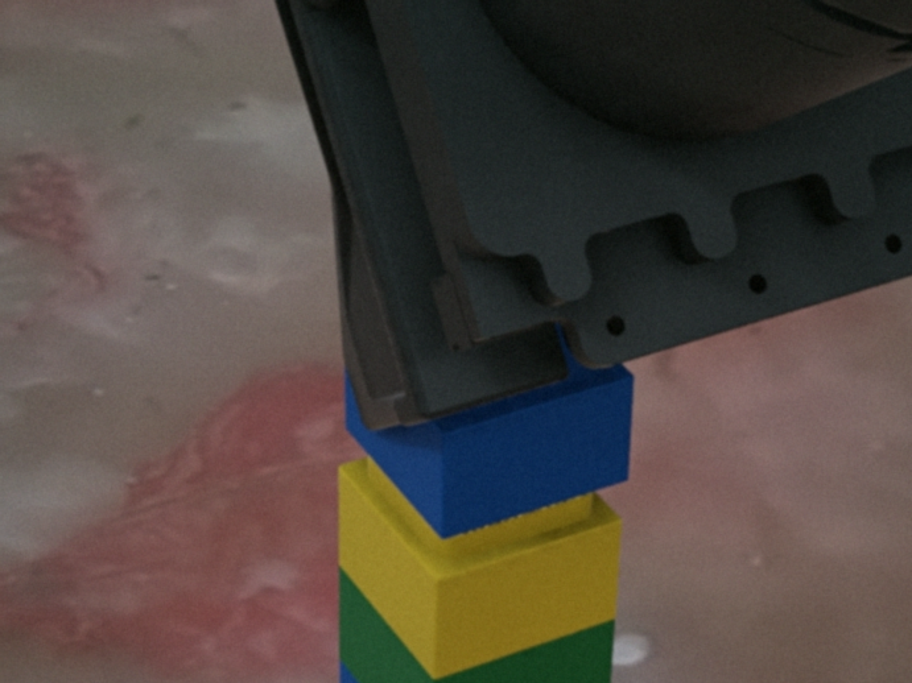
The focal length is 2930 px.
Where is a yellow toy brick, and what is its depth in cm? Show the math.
Location: (488, 612)
Endpoints: (339, 556), (616, 601)
Apparent size = √((616 − 339)² + (601 − 556)²) = 281 px
True size ≈ 4.4 cm
Depth = focal length × true size / apparent size = 2930 × 4.4 / 281 = 45.9 cm
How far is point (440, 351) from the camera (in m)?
0.356
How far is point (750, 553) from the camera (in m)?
0.589
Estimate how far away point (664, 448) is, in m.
0.617
